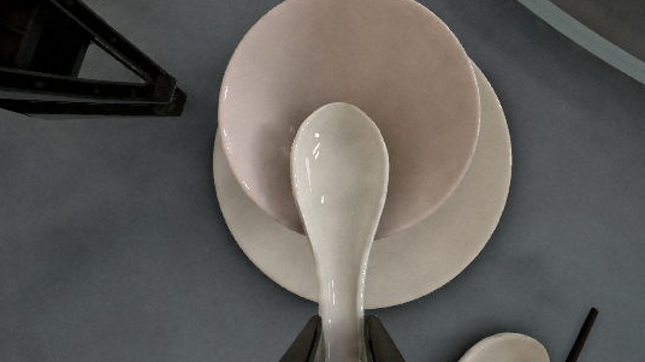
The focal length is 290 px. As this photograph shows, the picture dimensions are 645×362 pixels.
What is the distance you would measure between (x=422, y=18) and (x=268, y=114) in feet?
0.279

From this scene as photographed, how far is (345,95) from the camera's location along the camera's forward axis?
16.9cm

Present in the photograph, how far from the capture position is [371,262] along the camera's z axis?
0.177m

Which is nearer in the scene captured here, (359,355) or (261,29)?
(359,355)

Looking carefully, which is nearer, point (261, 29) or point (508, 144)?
point (261, 29)

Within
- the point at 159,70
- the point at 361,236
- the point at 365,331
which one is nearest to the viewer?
the point at 365,331

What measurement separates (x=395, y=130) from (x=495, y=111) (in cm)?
6.4

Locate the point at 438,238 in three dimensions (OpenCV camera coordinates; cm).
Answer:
(7.2, 3.6, 17.2)

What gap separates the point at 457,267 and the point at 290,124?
5.02 inches

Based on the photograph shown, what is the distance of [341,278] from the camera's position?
0.100m

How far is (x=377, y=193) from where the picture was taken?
4.71 inches

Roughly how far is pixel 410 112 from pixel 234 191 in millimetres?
117

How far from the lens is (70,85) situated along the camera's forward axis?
14.4cm

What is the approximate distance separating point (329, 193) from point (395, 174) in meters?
0.047

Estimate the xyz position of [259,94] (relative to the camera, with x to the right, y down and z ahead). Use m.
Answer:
(-0.031, -0.043, 0.146)

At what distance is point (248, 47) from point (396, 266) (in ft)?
0.467

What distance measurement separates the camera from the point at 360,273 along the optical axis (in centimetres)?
9.8

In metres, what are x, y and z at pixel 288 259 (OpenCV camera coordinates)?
(-0.021, 0.049, 0.180)

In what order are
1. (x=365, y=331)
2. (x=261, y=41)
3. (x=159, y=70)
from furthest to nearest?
(x=159, y=70)
(x=261, y=41)
(x=365, y=331)

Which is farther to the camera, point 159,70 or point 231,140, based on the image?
point 159,70

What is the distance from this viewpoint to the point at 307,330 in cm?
8.1

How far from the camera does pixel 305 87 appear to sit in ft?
0.536

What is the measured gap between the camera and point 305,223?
10.9 cm
